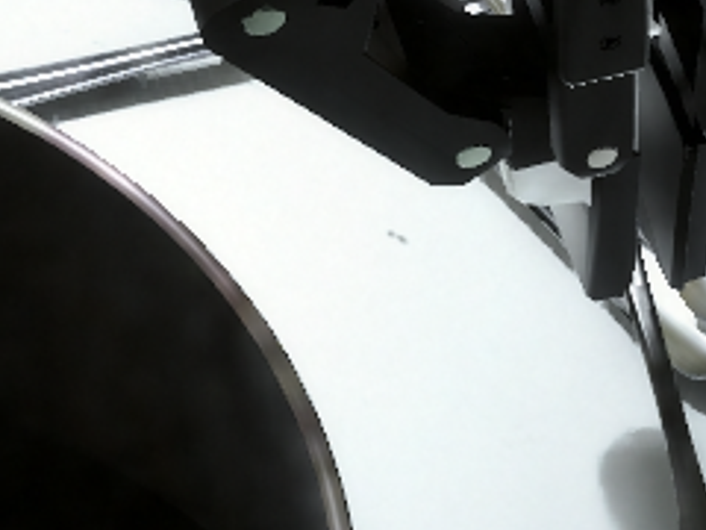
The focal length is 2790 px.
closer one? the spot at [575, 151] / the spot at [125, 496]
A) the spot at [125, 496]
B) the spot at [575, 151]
B)
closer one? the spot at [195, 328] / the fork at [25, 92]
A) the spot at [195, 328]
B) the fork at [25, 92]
A)
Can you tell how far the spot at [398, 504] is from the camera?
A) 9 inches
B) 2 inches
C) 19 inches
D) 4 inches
C)
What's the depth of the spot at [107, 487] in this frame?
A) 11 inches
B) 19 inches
B)
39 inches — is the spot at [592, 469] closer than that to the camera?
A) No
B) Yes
B)
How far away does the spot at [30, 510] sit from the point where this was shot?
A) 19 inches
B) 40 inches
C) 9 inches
A)
